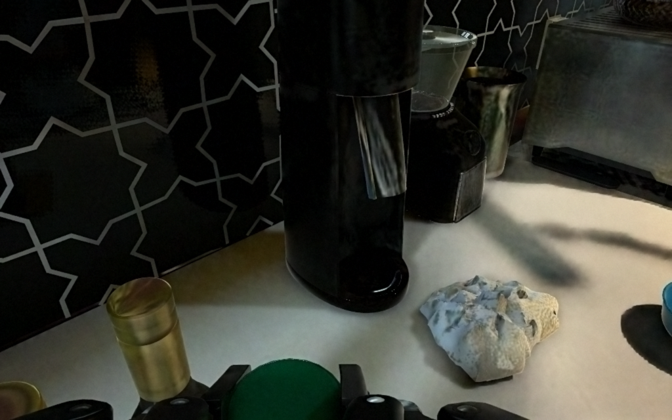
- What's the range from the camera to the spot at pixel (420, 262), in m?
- 0.633 m
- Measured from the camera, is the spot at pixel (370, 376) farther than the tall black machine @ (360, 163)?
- No
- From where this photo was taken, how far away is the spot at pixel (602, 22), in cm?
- 82.0 cm
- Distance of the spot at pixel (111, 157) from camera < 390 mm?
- No
